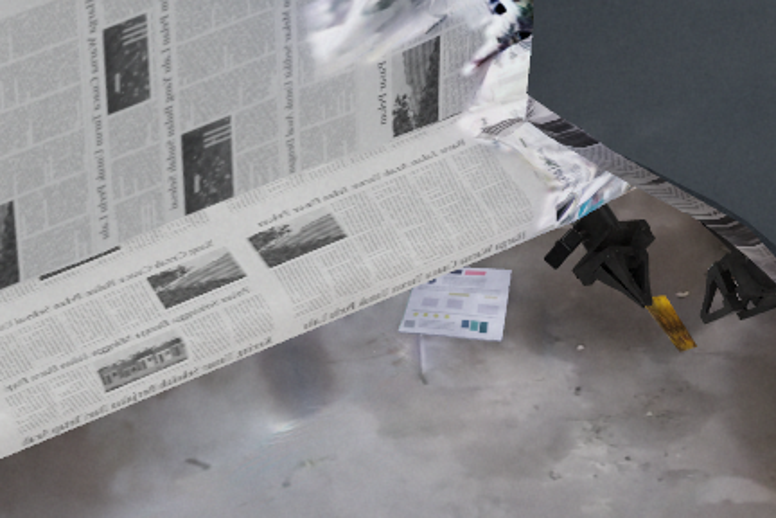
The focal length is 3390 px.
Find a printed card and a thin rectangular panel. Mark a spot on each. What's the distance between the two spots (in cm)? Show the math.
Printed card: at (482, 310), depth: about 462.9 cm
Thin rectangular panel: at (665, 308), depth: about 437.6 cm
Gap in the image plane: about 23.5 cm
Depth gap = 462.9 - 437.6 = 25.3 cm
Total distance = sqrt(gap in the image plane^2 + depth gap^2) = sqrt(23.5^2 + 25.3^2) = 34.5 cm
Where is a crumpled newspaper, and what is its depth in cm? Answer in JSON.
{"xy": [595, 196], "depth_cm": 407.9}
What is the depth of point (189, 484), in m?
4.41
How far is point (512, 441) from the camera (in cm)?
443.1
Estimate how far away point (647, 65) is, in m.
3.86
